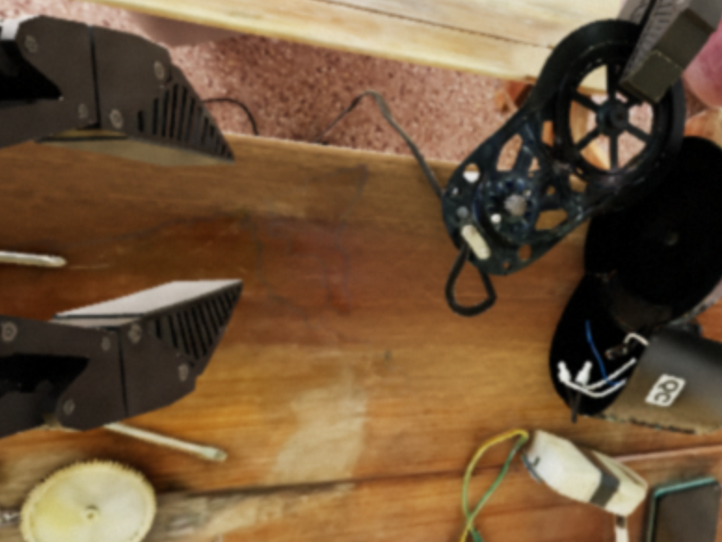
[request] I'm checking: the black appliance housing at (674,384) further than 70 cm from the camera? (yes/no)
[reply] no
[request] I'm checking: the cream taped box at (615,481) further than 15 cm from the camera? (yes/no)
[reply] yes
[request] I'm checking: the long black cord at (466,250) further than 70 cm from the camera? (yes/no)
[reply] no
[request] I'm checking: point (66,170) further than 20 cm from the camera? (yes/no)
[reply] yes
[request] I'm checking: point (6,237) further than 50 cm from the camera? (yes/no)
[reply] no
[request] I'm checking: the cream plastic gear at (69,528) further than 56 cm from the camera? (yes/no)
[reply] no
